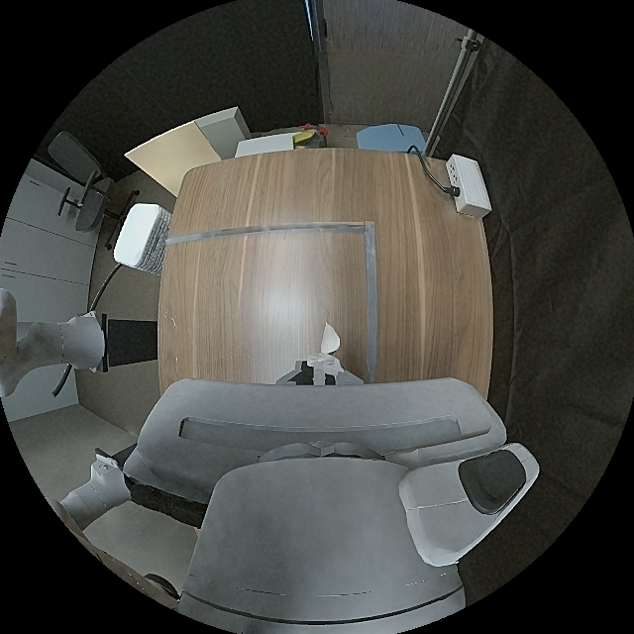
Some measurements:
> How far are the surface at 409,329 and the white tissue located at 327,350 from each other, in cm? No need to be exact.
21 centimeters
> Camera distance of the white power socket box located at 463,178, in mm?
338 millimeters
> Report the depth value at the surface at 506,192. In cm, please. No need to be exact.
27 centimeters
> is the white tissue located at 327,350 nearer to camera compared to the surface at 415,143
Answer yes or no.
yes
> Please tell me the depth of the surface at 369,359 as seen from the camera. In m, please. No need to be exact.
0.39 meters
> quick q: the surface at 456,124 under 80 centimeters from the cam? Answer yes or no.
yes
